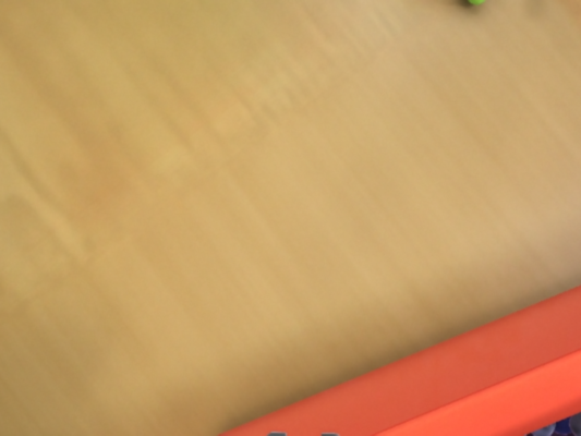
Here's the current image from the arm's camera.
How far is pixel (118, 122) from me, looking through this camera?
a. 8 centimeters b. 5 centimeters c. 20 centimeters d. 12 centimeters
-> c
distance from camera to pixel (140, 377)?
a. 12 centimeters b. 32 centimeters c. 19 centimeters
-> c
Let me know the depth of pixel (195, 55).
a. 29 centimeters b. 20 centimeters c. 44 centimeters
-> b
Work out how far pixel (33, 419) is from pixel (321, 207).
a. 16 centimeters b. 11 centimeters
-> b
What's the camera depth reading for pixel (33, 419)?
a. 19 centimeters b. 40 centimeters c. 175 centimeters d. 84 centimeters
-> a
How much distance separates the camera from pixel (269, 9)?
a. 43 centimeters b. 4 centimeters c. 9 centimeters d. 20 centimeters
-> d
